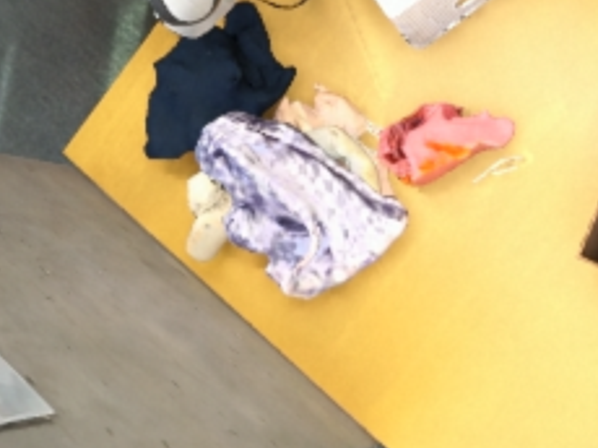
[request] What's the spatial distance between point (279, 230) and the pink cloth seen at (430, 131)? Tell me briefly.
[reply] Roughly 0.3 meters in a straight line.
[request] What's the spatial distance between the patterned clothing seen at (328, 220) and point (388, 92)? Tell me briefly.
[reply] Roughly 0.2 meters in a straight line.
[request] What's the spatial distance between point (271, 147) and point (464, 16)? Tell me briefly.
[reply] Roughly 0.4 meters in a straight line.
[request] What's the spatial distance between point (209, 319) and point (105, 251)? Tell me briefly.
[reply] Roughly 0.2 meters in a straight line.
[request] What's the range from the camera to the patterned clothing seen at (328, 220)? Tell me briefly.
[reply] Close to 1.5 meters.
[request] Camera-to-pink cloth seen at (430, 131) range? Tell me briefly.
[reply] Estimated at 1.5 meters.
